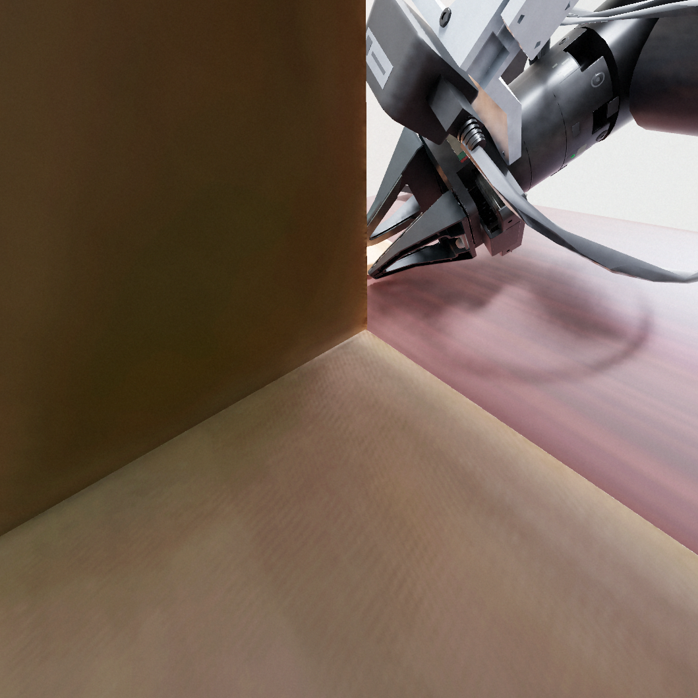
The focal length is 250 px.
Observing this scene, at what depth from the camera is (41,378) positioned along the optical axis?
0.234 feet

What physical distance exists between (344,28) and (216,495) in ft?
0.48

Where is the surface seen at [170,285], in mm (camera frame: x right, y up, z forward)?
(-51, 18, 78)

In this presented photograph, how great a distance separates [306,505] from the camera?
81 mm

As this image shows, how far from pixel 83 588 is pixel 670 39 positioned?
0.879 feet

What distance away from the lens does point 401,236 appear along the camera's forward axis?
0.17m

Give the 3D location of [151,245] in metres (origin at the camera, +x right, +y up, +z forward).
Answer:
(-0.051, 0.027, 0.071)

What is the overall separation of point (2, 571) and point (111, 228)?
0.10 meters

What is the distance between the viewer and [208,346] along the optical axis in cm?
9.5

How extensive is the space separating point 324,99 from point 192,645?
5.97 inches

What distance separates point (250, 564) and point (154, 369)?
6.7 centimetres

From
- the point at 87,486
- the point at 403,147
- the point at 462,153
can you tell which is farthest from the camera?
the point at 403,147

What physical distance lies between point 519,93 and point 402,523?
0.690 ft

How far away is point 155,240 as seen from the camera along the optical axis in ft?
0.23

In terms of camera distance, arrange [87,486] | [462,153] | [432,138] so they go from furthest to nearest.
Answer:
[462,153], [432,138], [87,486]

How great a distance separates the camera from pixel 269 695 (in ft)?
0.18

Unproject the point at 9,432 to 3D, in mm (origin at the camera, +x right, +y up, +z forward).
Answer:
(-89, -23, 73)

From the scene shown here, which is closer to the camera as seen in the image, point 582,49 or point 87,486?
point 87,486

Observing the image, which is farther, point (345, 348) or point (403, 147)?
point (403, 147)

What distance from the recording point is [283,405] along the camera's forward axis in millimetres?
112

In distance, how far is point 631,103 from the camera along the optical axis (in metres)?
0.11

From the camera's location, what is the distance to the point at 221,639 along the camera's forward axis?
0.06 m

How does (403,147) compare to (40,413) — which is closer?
(40,413)
